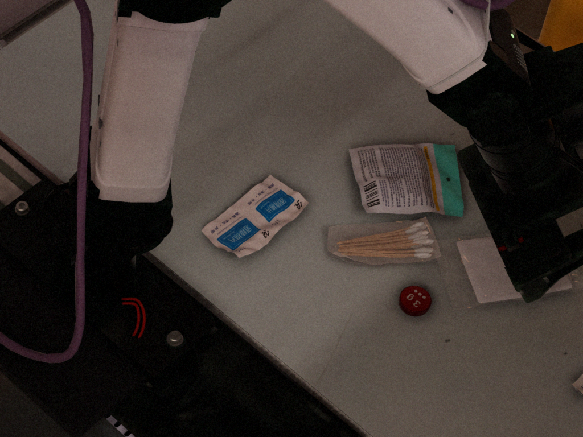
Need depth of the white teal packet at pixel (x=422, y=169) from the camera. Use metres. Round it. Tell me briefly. Roughly 1.25 metres.
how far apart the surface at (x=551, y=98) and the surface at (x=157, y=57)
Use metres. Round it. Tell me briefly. 0.28 metres
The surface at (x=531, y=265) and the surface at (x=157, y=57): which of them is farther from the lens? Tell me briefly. The surface at (x=531, y=265) is further away.
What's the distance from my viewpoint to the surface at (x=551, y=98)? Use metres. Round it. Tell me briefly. Looks like 0.99 metres.
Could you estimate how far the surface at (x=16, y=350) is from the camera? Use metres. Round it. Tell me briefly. The camera is 1.07 metres from the surface at (x=16, y=350).
